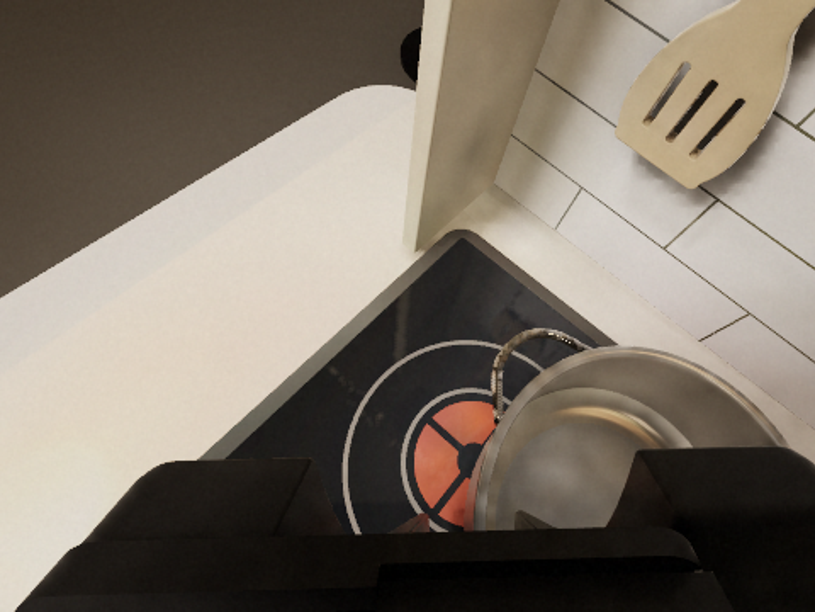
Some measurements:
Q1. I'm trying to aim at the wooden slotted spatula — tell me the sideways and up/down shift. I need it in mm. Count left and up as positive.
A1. (-71, +147)

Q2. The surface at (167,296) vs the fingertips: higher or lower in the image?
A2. Higher

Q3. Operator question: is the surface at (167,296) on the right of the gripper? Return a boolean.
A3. False

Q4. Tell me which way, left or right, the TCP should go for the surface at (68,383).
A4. left

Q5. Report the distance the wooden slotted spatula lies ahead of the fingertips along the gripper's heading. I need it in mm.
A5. 34

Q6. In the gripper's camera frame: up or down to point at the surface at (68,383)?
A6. up

